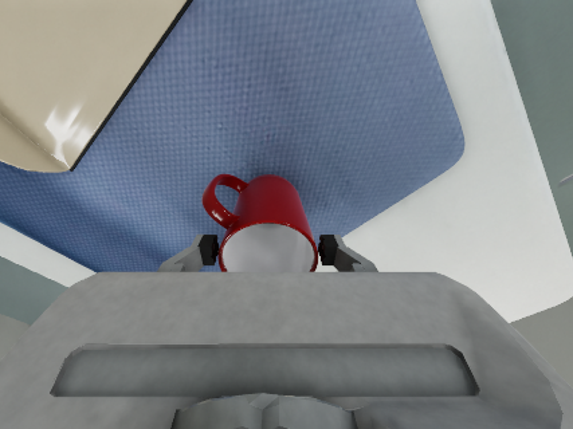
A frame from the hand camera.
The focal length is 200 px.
Q: What's the depth to the red cup at 267,207?
A: About 139 mm
Q: Say which is more distant from the camera: the point at 250,207 or the point at 401,295.
A: The point at 250,207
Q: Give me the range from the camera to the point at 136,378.
A: About 66 mm
Q: How far off is the point at 405,51 from whoever took this picture?
A: About 166 mm
Q: For the point at 175,317 and the point at 273,66, which is farther from the camera?
A: The point at 273,66
Q: What distance is there between the red cup at 267,207 and the point at 267,106?
A: About 96 mm
Q: Depth estimate for the point at 267,106, please.
A: About 175 mm
